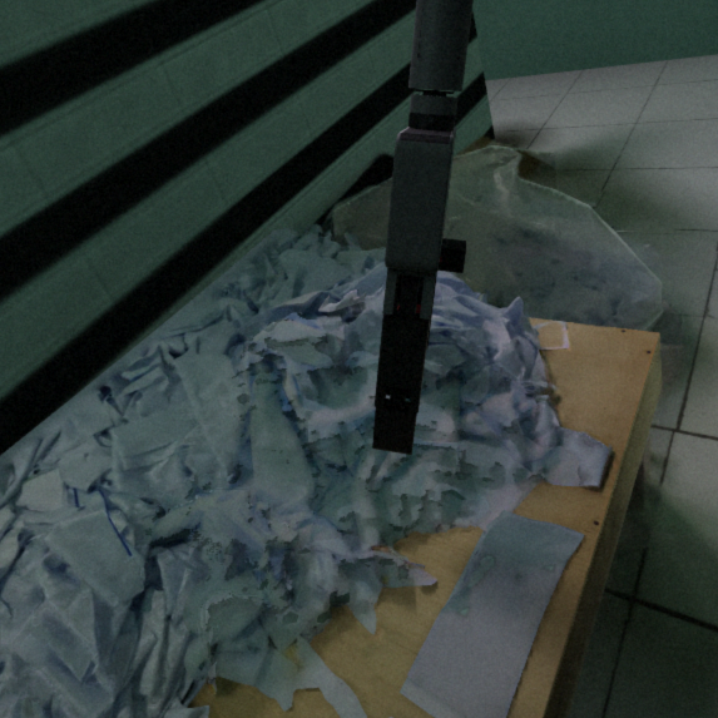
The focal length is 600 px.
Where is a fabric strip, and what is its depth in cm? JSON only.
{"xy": [529, 556], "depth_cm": 67.1}
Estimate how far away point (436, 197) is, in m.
0.48
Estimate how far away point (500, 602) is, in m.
0.64
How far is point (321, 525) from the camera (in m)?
0.71
